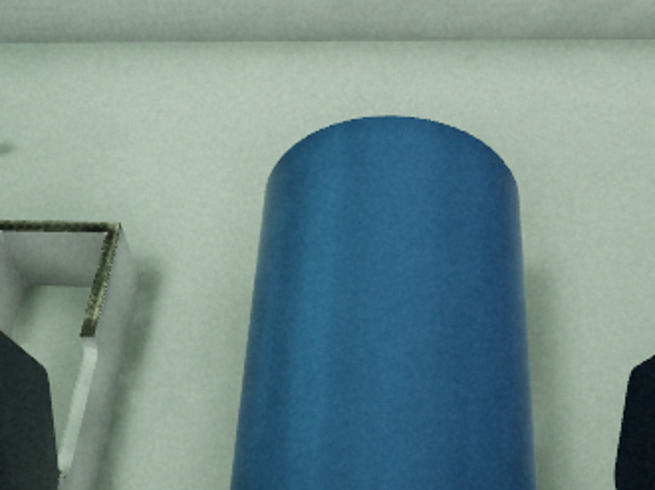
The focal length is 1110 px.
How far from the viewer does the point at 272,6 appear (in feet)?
0.59

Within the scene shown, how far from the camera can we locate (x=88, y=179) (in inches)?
6.73

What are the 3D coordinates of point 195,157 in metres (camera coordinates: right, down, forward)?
(-0.021, -0.014, 0.172)

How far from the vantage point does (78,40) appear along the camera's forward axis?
0.624 feet

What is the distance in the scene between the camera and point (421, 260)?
0.12 m

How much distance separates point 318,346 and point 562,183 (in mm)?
65

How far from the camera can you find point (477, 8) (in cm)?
17.8

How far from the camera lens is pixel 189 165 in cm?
17.1

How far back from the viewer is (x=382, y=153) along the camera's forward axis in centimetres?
12.6

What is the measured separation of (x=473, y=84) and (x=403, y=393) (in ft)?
0.27

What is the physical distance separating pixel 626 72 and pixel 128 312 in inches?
3.41

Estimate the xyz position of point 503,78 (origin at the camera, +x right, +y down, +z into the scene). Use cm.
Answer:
(2.8, -2.7, 17.8)

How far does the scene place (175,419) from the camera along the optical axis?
144 mm

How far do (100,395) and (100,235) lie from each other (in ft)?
0.07
